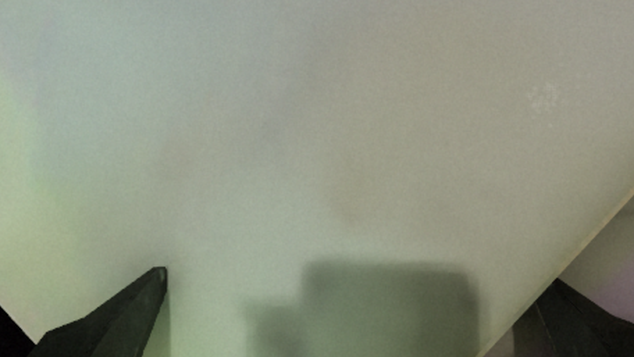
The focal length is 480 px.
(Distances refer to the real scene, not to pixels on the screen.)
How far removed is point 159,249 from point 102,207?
2.2cm

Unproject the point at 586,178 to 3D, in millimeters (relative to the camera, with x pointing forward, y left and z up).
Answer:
(107, -62, 0)

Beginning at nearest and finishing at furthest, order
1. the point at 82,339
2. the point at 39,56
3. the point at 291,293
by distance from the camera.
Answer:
1. the point at 82,339
2. the point at 291,293
3. the point at 39,56

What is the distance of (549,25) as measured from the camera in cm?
10.9

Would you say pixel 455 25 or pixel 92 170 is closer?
pixel 455 25

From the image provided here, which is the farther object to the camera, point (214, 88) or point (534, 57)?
point (214, 88)

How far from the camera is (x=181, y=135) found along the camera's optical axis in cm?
13.6

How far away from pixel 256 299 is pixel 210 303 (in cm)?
1.4

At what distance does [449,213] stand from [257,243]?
0.167 feet

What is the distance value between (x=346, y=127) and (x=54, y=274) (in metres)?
0.10

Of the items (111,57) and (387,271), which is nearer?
(387,271)

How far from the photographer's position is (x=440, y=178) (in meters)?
0.12

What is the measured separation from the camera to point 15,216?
0.498 feet

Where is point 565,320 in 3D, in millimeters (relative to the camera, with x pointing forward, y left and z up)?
(110, -58, -33)

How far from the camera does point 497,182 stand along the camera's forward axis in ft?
0.37

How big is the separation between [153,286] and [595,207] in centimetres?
11.0

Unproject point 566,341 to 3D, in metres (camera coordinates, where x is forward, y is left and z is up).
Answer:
(0.109, -0.058, -0.038)

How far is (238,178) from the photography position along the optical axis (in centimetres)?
13.1

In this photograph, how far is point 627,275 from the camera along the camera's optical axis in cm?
14.1

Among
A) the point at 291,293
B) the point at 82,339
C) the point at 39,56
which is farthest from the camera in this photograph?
the point at 39,56

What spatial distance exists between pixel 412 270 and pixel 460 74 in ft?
0.16

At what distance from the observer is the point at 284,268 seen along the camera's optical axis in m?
0.13

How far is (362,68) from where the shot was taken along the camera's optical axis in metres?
0.12
